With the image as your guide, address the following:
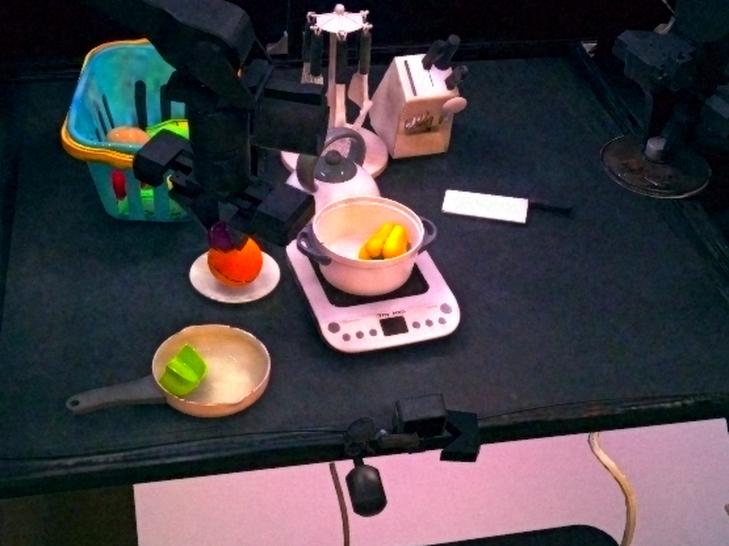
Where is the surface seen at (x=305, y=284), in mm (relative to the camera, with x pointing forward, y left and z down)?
(1271, 64, 12)

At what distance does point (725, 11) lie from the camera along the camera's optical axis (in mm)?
1065

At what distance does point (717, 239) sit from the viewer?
141.8cm

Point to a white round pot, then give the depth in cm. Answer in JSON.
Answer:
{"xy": [343, 225], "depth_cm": 131.3}

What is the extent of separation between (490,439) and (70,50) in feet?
2.813

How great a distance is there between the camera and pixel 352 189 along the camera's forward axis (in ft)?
4.482

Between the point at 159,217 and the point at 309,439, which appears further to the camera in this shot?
the point at 159,217

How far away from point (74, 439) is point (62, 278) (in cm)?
24.7

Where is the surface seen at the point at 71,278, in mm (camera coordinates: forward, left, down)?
(1306, 326, 7)

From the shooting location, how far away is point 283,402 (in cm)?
117.5

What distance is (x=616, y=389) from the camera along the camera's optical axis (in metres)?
1.219

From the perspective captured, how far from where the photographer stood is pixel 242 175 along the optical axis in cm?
113.7

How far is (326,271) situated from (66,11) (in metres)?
0.618

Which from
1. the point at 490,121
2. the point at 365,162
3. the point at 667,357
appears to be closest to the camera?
the point at 667,357

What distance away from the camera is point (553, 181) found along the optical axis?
4.987 ft

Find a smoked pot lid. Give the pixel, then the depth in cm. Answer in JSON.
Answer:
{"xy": [619, 155], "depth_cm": 125.8}

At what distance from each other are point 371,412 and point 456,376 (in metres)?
0.107

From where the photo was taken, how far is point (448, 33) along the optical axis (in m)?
1.754

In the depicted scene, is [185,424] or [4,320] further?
[4,320]

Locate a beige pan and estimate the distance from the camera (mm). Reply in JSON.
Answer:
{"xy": [234, 362], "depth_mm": 1211}
